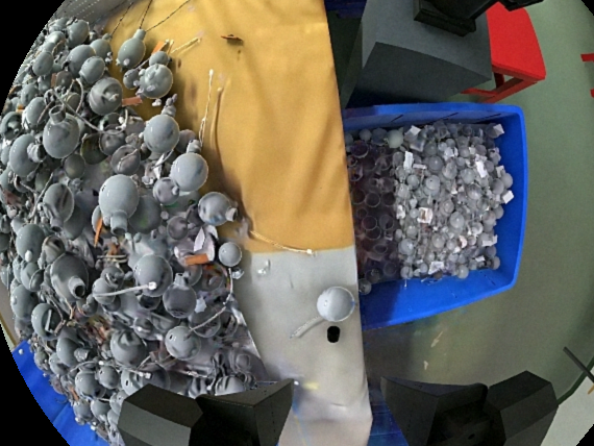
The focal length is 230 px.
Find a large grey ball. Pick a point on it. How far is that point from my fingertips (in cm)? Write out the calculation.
Where the fingertips would meet: pixel (337, 383), depth: about 13.3 cm
Large grey ball: pixel (336, 301), depth: about 20.7 cm
Forward = object depth - fingertip depth = 20.7 - 13.3 = 7.4 cm
Right of the fingertips: about 0.2 cm
Down from the fingertips: about -3.7 cm
Distance = sqrt(forward^2 + right^2 + down^2) = sqrt(7.4^2 + 0.2^2 + (-3.7)^2) = 8.3 cm
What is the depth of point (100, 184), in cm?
14.3
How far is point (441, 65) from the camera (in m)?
0.192
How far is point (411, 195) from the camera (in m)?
0.450
